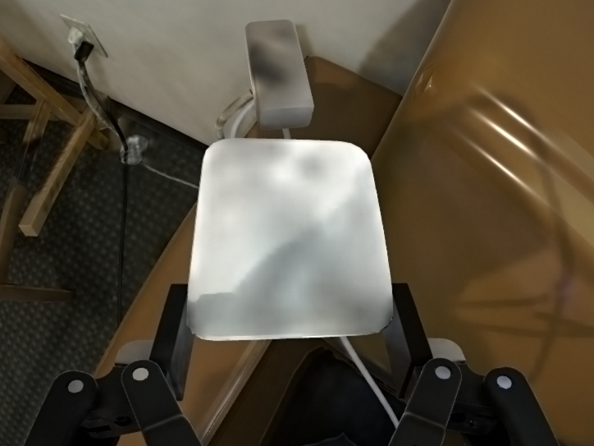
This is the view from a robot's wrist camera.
depth to the spot at pixel (477,268) = 17.9 centimeters
the white power adapter @ (259,243) depth = 14.3 centimeters
sensor-to-spot at pixel (342,243) distance = 14.4 centimeters
nearer item, the spot at pixel (297,408) vs the spot at pixel (24,131) = the spot at pixel (297,408)
the spot at pixel (174,208) depth = 99.1 centimeters
direct distance the spot at pixel (284,155)–the white power adapter @ (259,243) = 3.6 centimeters
the spot at pixel (284,155) distance from lens = 15.5 centimeters
